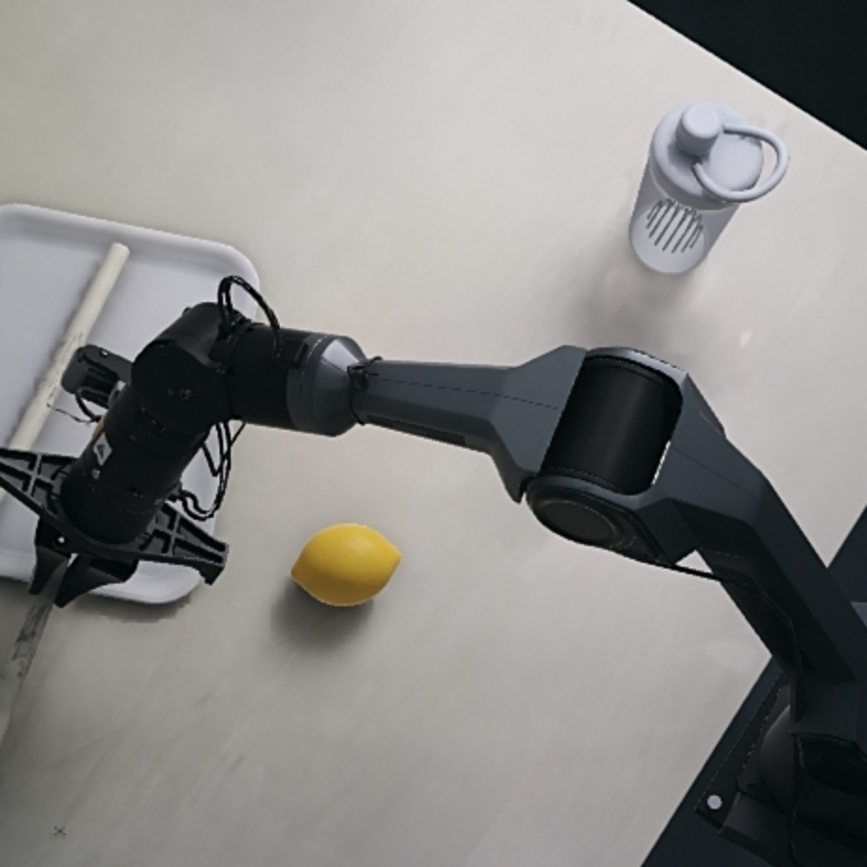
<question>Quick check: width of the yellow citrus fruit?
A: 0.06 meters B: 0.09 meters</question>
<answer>A: 0.06 meters</answer>
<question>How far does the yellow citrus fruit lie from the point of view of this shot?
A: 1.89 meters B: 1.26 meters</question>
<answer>A: 1.89 meters</answer>
